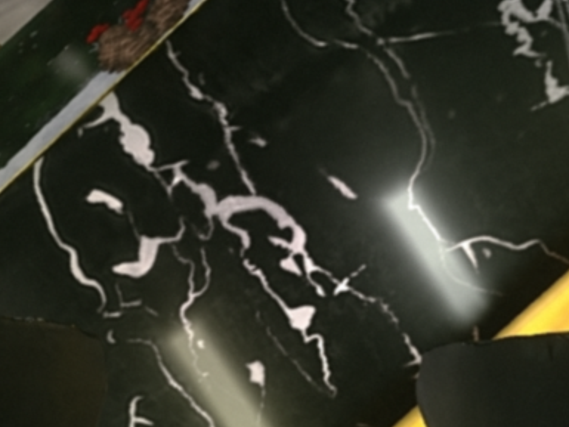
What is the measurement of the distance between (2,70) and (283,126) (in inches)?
3.12

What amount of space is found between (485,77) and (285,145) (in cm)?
6.0

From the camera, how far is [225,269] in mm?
181

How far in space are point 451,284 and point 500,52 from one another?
68 mm

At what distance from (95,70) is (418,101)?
0.300 feet

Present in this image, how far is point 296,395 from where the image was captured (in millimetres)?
181

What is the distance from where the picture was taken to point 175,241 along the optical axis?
0.182 m

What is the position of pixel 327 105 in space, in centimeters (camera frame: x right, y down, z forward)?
(1.2, -3.2, 18.0)

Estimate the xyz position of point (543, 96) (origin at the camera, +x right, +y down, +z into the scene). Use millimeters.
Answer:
(74, -33, 179)

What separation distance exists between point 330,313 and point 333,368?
1.6 cm

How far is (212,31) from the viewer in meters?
0.181

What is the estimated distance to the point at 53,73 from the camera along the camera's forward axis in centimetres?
14.7

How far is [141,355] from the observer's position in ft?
0.597

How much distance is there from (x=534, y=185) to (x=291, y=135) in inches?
2.80

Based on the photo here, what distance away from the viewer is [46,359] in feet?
0.266

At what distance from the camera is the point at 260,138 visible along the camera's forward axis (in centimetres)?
18.1

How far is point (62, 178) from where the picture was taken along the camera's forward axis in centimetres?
18.3

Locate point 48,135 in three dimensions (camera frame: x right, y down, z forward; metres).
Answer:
(-0.068, -0.023, 0.174)
